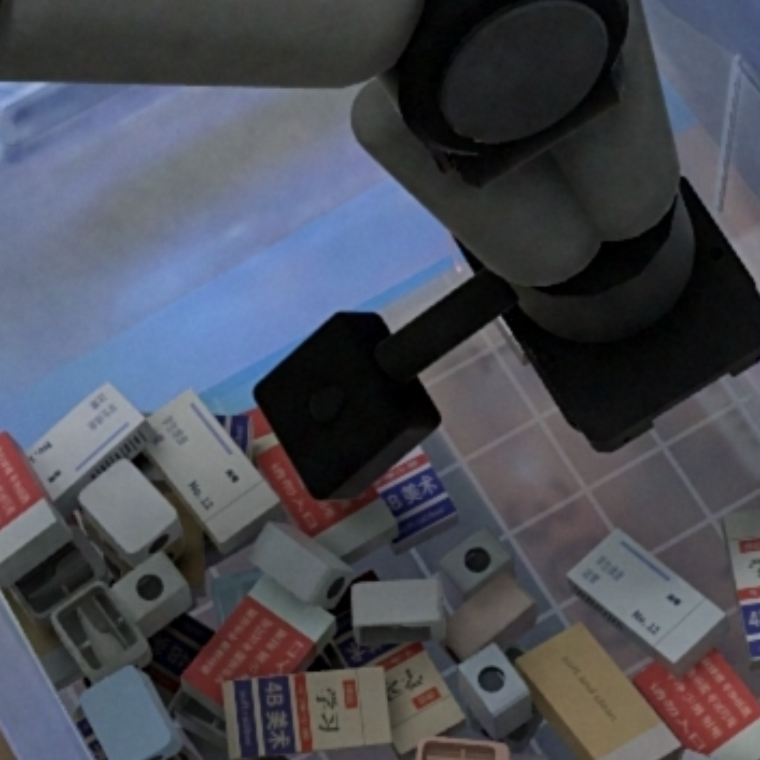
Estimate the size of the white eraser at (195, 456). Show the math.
Real span ≈ 5.1 cm
Opposite edges: (157, 409), (256, 532)
Span in the image = √((256 - 157)² + (532 - 409)²) = 158 px
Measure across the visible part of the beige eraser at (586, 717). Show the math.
Real span ≈ 2.7 cm
Opposite edges: (561, 738), (630, 683)
Span in the image = √((630 - 561)² + (738 - 683)²) = 88 px
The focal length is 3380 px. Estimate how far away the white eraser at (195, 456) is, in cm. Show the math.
Distance = focal length × real span / span in the image = 3380 × 5.1 / 158 = 109.1 cm
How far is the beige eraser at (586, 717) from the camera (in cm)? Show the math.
Distance = focal length × real span / span in the image = 3380 × 2.7 / 88 = 103.7 cm
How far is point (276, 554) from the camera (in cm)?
104.4
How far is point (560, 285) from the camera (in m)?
0.945
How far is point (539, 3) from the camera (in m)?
0.823
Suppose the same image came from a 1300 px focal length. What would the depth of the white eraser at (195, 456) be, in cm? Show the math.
Distance = focal length × real span / span in the image = 1300 × 5.1 / 158 = 42.0 cm
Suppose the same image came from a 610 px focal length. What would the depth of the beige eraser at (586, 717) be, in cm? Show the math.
Distance = focal length × real span / span in the image = 610 × 2.7 / 88 = 18.7 cm
